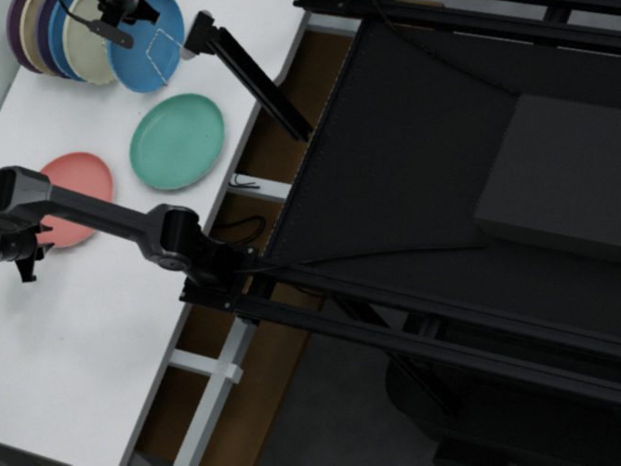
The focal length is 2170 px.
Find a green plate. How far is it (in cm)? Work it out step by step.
Position in the image: (163, 153)
Opposite edges: (139, 179), (215, 103)
Size in pixels = √((215 - 139)² + (179 - 103)²) = 107 px
True size ≈ 19.8 cm
Depth = focal length × true size / size in pixels = 2170 × 19.8 / 107 = 401.6 cm
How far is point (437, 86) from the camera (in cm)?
371.4
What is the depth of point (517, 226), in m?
3.430
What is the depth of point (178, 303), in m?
3.872
